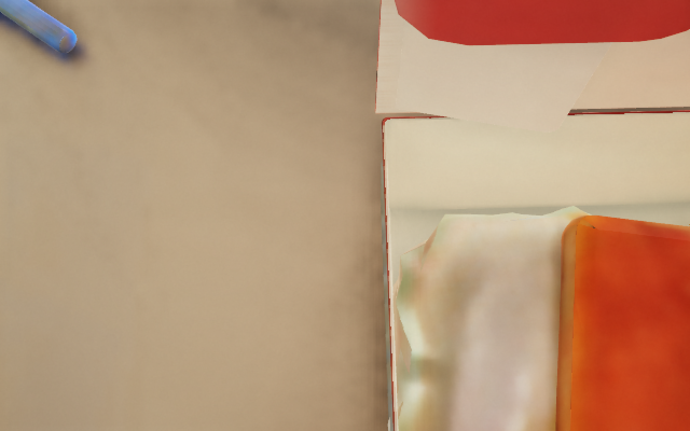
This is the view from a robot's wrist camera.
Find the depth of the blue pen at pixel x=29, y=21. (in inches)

approximately 9.6 inches

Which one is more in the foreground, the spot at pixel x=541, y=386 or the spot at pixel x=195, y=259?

the spot at pixel x=541, y=386

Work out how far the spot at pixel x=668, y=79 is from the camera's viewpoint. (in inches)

approximately 6.4 inches

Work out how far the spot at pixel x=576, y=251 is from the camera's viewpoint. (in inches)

approximately 6.8 inches

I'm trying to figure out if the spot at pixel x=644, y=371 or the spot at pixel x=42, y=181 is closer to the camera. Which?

the spot at pixel x=644, y=371

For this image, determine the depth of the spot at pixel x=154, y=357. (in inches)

approximately 8.2 inches

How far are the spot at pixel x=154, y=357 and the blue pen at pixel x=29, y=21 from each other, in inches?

approximately 4.5 inches

